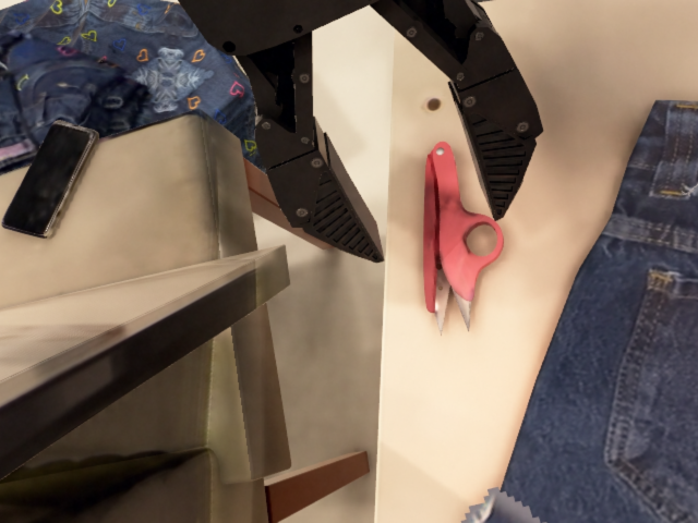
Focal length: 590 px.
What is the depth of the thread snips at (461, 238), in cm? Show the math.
True size ≈ 4.6 cm
Endpoints: (423, 238), (503, 238)
Size in pixels = 503 - 423 = 80 px
Distance = focal length * true size / size in pixels = 590 * 4.6 / 80 = 33.9 cm
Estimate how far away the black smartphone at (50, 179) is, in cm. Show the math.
True size ≈ 15.6 cm
Endpoints: (23, 234), (77, 125)
Size in pixels = sqrt((77 - 23)^2 + (234 - 125)^2) = 122 px
Distance = focal length * true size / size in pixels = 590 * 15.6 / 122 = 75.4 cm
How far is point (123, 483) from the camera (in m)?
0.483
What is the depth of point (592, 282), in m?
0.311
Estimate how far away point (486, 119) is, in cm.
23.6
